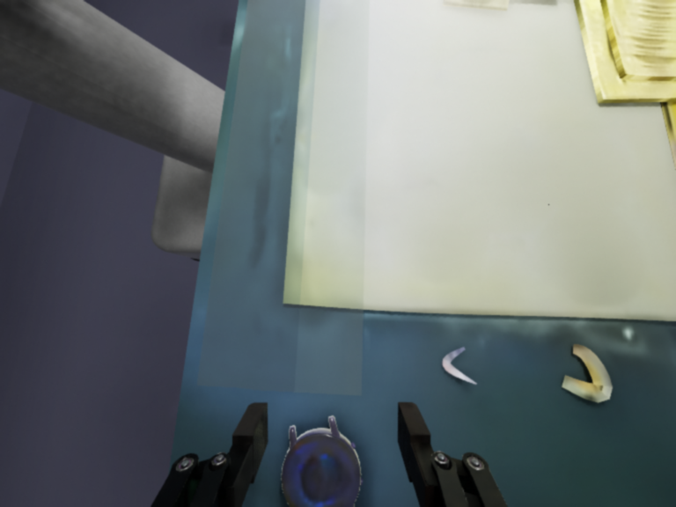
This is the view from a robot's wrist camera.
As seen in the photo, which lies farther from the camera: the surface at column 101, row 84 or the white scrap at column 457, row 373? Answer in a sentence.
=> It's the surface at column 101, row 84.
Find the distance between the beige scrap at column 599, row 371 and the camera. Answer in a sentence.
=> I'd say 156 mm.
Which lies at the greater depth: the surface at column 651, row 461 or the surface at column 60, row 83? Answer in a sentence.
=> The surface at column 60, row 83 is more distant.
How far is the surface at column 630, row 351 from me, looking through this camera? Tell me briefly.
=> 160 mm, roughly.
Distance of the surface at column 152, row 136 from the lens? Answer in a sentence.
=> I'd estimate 423 mm.
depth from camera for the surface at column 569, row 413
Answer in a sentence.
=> It's 155 mm away.
